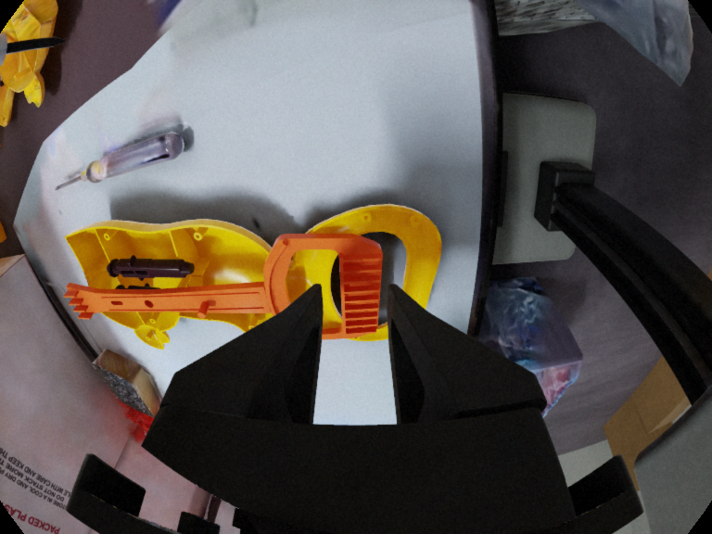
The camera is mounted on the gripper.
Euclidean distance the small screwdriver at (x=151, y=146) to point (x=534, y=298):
1.093 m.
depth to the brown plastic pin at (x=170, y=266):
0.126 m.
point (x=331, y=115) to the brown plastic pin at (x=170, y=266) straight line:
0.105 m.
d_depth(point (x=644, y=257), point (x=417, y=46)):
0.194 m.
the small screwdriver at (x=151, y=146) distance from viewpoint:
0.107 m.
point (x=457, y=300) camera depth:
0.162 m.
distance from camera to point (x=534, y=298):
0.904 m.
